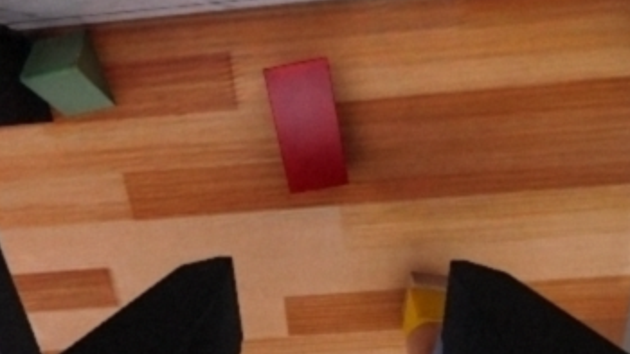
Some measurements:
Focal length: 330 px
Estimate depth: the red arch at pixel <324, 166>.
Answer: Roughly 6.3 inches
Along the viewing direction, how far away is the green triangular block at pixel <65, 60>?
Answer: Roughly 6.6 inches
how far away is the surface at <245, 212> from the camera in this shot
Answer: Roughly 7.9 inches
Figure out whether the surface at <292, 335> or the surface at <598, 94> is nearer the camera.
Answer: The surface at <598, 94>
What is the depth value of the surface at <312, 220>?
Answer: Roughly 7.9 inches
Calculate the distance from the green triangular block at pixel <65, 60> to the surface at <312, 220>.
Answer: Roughly 5.9 inches
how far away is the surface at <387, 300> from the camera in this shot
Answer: Roughly 8.3 inches
